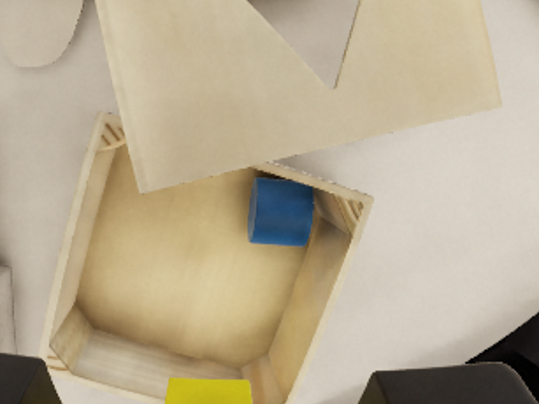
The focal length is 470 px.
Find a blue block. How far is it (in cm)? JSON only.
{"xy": [274, 201], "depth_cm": 24.1}
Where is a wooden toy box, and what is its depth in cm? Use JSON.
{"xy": [234, 86], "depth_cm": 13.3}
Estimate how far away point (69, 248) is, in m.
0.203
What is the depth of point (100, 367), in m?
0.229
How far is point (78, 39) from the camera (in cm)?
24.7
